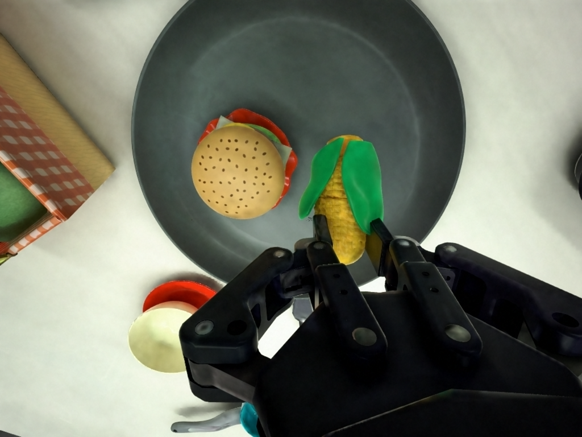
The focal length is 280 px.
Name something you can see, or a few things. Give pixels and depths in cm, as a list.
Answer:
- toy corn (353, 160): 15.7 cm
- toy hamburger (245, 168): 17.7 cm
- red checkered basket (57, 161): 17.9 cm

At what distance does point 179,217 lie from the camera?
0.244m

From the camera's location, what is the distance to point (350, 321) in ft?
0.258

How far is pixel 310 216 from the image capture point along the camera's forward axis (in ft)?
0.853

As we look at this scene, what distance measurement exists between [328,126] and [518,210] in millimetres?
202

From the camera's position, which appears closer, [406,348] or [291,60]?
[406,348]

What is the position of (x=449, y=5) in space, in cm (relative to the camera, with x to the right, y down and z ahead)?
(11.6, -15.5, 20.1)

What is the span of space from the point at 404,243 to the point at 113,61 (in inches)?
9.77

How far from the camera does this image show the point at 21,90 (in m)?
0.190

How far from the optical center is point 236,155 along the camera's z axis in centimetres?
17.4

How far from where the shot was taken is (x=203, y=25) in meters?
0.188

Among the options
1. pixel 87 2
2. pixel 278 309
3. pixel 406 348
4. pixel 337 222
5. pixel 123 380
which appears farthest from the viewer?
pixel 123 380

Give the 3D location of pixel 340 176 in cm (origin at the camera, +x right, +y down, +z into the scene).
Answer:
(2.9, -2.4, 16.0)

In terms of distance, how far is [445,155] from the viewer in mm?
219

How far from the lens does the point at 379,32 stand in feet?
0.642

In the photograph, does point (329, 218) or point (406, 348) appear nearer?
point (406, 348)

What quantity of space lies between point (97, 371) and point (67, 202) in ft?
0.971

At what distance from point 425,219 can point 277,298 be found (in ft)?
0.549
